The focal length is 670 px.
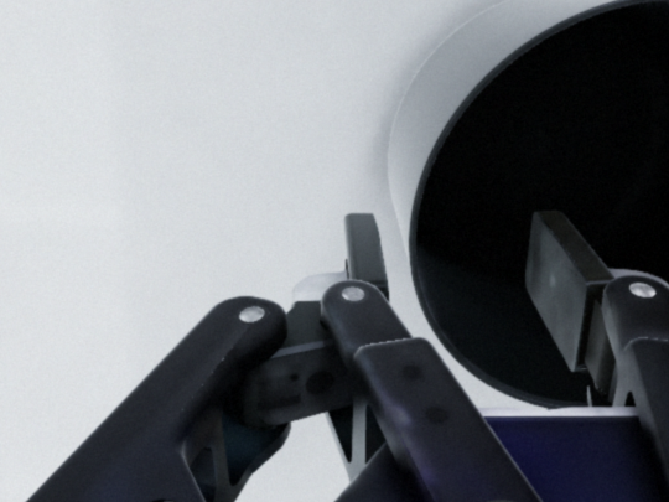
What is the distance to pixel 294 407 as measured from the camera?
0.407ft

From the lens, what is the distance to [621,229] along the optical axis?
27.9cm

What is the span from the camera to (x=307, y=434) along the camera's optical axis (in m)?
0.324

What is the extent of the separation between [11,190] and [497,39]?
19.2 cm

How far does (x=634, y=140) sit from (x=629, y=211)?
0.029 metres

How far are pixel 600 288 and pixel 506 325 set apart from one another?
4.70 inches

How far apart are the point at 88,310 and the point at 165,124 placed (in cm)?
9.0

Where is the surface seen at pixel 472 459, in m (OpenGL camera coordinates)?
(0.016, -0.025, -0.081)

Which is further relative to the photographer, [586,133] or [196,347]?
[586,133]

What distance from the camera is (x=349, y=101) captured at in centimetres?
25.6

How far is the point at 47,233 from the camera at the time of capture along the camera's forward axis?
10.66 inches

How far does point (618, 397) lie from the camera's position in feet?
0.358

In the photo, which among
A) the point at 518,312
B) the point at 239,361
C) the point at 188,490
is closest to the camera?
the point at 188,490

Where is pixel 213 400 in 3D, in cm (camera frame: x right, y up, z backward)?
(-1.8, -2.2, -10.1)

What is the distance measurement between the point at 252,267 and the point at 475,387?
121 millimetres

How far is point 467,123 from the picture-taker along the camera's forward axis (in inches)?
10.25

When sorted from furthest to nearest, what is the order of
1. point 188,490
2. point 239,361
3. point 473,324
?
point 473,324
point 239,361
point 188,490

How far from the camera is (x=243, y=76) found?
249 millimetres

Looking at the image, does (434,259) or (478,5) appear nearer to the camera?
(478,5)

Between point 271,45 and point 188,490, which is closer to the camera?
point 188,490

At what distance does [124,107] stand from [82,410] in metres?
0.145

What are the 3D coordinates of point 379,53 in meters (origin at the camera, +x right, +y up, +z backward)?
(0.017, 0.074, -0.249)

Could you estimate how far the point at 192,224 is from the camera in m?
0.274
